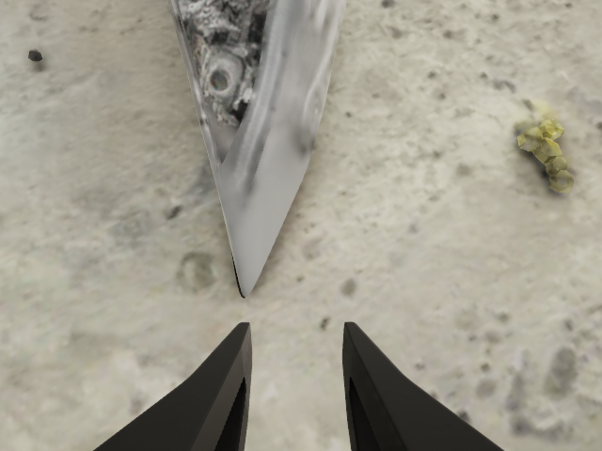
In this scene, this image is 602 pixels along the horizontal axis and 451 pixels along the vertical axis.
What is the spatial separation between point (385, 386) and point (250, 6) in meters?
0.187

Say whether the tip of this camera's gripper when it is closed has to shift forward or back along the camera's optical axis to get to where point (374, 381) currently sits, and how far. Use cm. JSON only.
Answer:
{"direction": "back", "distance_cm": 3.8}

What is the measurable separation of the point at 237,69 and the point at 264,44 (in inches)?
0.72

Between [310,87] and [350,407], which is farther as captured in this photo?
[310,87]

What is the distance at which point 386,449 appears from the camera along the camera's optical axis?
2.59 inches

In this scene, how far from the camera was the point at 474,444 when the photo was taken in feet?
0.185

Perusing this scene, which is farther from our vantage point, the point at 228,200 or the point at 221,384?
the point at 228,200

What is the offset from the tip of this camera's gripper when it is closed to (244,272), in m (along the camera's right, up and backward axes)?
(-0.031, 0.006, -0.110)

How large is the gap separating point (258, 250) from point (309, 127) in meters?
0.075

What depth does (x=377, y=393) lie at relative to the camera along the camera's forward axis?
0.071 metres

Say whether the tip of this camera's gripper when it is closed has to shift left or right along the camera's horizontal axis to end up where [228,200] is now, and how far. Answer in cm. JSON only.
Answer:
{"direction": "left", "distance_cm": 3.7}

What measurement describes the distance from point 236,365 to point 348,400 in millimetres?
33

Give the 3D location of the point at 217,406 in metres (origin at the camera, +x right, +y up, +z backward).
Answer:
(-0.015, -0.033, -0.071)

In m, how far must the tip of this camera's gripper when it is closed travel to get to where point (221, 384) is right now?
0.042

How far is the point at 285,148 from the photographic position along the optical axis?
8.34 inches

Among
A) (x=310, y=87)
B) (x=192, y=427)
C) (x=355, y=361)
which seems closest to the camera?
(x=192, y=427)

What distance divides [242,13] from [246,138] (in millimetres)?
61

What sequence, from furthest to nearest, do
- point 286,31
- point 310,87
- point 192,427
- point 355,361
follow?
point 310,87 → point 286,31 → point 355,361 → point 192,427

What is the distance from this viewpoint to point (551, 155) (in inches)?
9.74

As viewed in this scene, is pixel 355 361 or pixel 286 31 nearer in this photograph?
pixel 355 361

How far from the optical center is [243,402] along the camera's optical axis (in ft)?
0.322

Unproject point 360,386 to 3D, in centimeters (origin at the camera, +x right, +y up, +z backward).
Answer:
(1.3, -3.5, -8.5)

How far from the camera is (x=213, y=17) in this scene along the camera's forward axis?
0.198m

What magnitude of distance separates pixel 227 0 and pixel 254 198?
9.9 centimetres

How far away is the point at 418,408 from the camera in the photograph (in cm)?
6.6

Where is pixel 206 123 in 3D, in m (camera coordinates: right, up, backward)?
(-0.049, 0.053, -0.202)

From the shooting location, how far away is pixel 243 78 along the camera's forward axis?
200 mm
